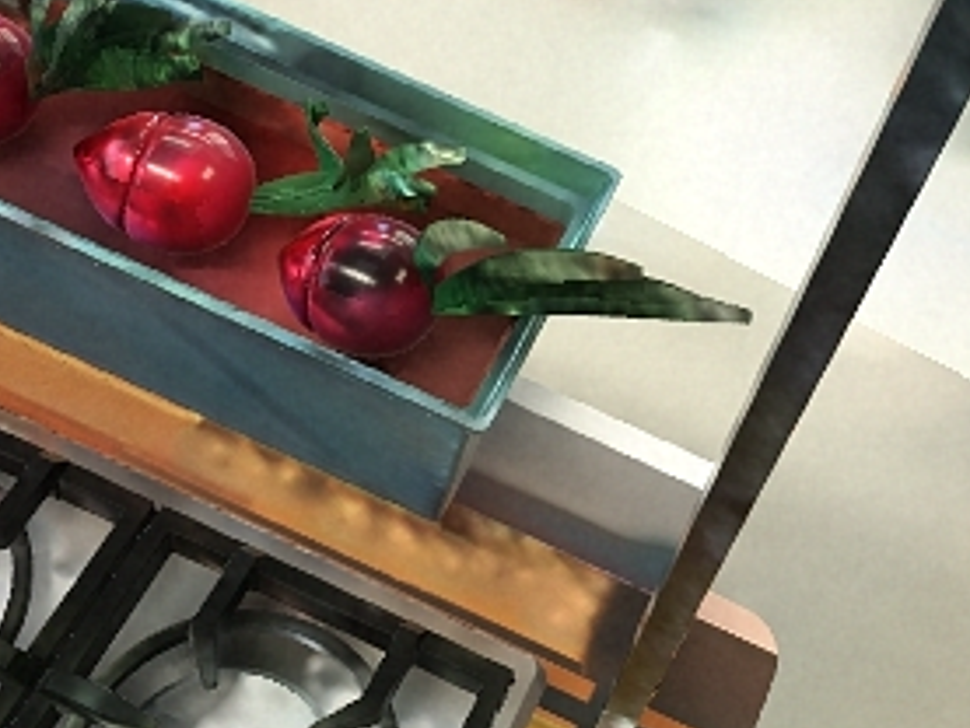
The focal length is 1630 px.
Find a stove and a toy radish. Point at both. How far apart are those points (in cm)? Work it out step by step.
Stove: pixel (134, 547), depth ~ 56.6 cm
Toy radish: pixel (138, 162), depth ~ 49.1 cm
Offset across the image ~ 13.6 cm
Depth offset = 56.6 - 49.1 = 7.5 cm
Distance = sqrt(offset across the image**2 + depth offset**2) = sqrt(13.6**2 + 7.5**2) = 15.5 cm
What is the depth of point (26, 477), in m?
0.562
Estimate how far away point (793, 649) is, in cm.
122.0
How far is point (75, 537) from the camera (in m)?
0.579
